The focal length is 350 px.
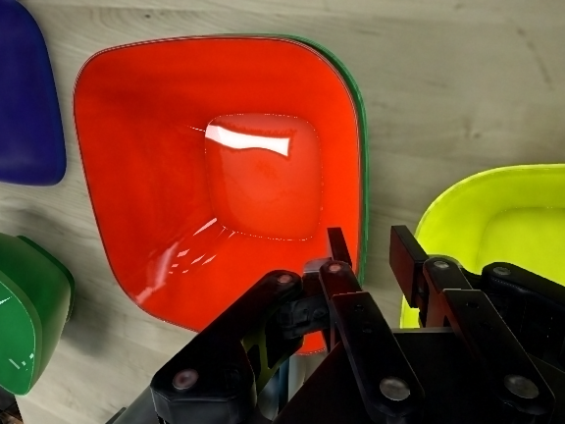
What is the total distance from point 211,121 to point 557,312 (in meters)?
0.26

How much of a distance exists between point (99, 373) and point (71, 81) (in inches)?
16.09

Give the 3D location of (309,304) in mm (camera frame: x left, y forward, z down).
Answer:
(-9, 119, 32)

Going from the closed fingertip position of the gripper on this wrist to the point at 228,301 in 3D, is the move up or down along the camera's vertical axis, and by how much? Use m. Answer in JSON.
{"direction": "down", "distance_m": 0.055}

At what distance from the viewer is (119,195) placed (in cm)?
27.4

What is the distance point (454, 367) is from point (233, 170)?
0.24 meters

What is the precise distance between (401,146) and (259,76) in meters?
0.11

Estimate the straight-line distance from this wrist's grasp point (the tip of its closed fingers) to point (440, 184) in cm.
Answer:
11.2

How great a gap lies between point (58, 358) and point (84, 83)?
504 millimetres

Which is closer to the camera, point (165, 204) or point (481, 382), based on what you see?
point (481, 382)

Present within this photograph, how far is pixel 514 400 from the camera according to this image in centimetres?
6.5

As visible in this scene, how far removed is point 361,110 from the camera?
17.1cm

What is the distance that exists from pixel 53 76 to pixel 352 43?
30.2 centimetres

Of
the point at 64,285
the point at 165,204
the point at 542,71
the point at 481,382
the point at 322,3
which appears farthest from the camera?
the point at 64,285

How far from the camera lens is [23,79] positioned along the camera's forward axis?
1.118ft

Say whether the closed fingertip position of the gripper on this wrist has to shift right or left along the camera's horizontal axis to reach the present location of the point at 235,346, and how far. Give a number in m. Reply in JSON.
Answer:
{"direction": "left", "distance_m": 0.052}

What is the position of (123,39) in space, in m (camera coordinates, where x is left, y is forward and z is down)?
(0.139, 0.312, -0.150)

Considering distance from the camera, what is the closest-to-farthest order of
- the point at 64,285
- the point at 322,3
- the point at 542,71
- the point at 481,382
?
the point at 481,382
the point at 542,71
the point at 322,3
the point at 64,285

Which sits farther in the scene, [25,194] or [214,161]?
[25,194]

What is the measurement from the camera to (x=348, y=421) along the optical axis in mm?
71

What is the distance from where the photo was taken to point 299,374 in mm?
340

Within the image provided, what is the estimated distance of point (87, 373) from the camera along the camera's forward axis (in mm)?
540

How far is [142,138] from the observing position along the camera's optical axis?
273 mm

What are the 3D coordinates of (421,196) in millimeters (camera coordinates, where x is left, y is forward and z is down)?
(-104, 255, -11)

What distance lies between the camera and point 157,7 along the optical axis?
0.29 meters

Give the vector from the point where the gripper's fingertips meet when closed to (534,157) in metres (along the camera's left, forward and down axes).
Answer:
(-0.122, 0.048, -0.051)

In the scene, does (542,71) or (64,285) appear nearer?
(542,71)
